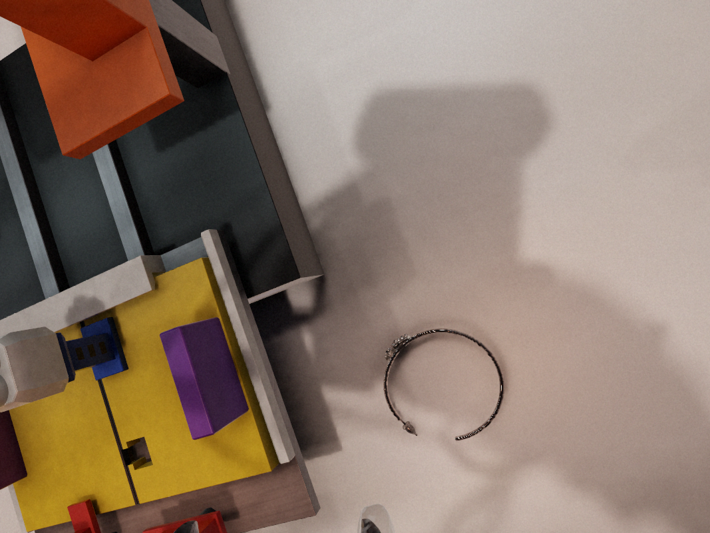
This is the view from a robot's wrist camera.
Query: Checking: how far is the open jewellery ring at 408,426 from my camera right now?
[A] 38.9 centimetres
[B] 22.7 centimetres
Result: B
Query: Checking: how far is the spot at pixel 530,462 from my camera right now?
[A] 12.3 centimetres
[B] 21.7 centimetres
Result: B
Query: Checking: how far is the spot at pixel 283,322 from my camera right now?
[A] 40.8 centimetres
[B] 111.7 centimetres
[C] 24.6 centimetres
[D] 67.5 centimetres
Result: C
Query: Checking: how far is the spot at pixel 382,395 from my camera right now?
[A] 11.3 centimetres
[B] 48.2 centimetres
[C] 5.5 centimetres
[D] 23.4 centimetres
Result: D
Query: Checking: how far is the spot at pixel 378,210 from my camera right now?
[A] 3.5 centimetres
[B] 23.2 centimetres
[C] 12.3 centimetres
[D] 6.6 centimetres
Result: B
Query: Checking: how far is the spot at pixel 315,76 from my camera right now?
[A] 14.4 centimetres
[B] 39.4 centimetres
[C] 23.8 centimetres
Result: C
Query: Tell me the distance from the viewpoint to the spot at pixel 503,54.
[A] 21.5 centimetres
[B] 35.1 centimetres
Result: A
